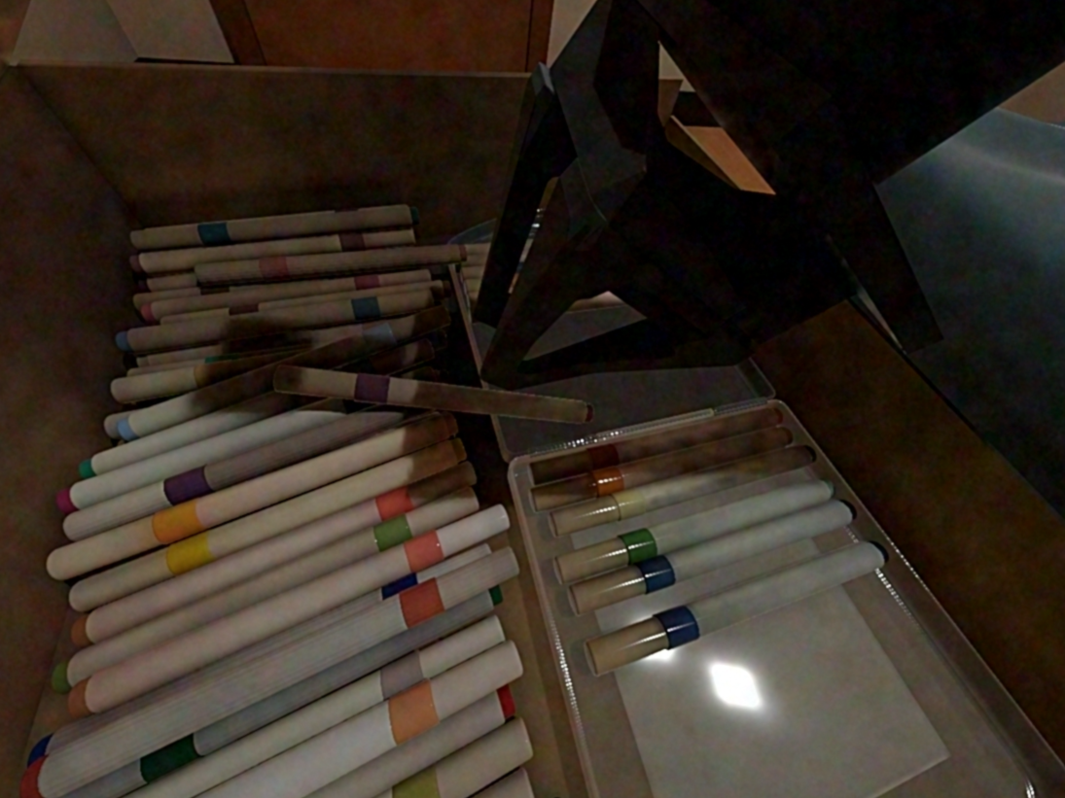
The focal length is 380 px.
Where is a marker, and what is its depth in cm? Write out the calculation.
Position in the image: (389, 389)
Opposite edges: (274, 378), (594, 411)
Size in the image = √((594 − 274)² + (411 − 378)²) = 322 px
Physical size ≈ 12.5 cm
Distance from the camera = focal length × physical size ÷ size in the image = 380 × 12.5 ÷ 322 = 14.8 cm
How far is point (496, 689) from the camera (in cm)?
11.6
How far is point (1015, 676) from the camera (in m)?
0.130
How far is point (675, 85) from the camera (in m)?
0.226
